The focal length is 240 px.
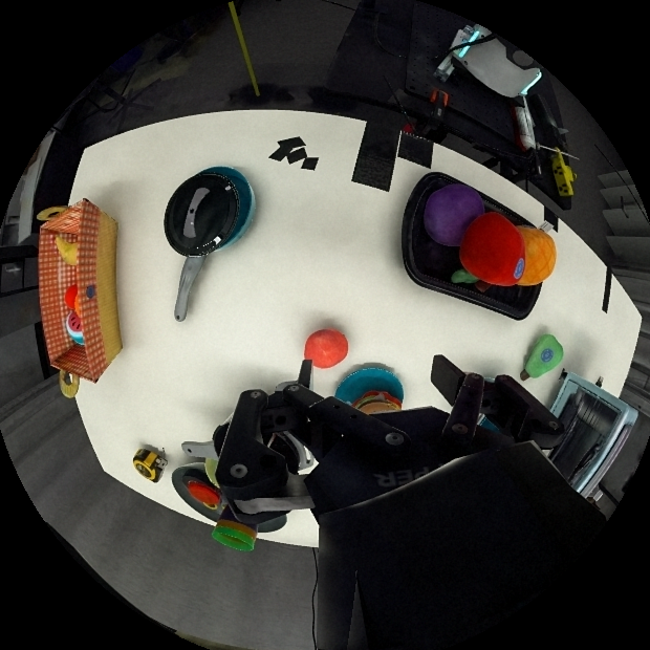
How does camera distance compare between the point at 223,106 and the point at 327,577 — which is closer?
the point at 327,577

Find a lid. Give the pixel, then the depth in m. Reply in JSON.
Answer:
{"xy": [186, 222], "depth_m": 0.229}

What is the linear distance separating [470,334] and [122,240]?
1.884 ft

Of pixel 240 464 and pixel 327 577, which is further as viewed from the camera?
pixel 240 464

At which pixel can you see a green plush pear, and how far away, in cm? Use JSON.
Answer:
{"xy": [542, 352], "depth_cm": 27.2}

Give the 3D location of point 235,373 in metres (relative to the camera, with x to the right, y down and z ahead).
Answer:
(-0.129, 0.070, 0.317)

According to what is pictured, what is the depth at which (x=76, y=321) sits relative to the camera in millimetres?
247

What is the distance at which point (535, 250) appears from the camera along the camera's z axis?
0.195 m

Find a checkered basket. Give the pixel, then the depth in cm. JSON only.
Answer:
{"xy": [108, 342], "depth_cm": 26.5}

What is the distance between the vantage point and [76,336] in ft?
0.784

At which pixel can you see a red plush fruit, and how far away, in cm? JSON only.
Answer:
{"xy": [486, 236], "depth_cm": 17.7}

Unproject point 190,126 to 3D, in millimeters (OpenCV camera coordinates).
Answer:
(-211, -312, 231)

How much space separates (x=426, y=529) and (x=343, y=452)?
0.048m

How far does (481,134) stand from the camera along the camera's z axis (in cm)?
26.1

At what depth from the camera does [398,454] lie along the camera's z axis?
62 mm

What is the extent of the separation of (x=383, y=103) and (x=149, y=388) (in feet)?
2.095

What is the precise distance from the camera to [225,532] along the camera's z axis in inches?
10.00

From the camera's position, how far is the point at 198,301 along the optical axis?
29.4 centimetres

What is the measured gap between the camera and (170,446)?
1.170ft

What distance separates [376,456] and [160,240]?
372mm

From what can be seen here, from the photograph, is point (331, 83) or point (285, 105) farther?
point (285, 105)
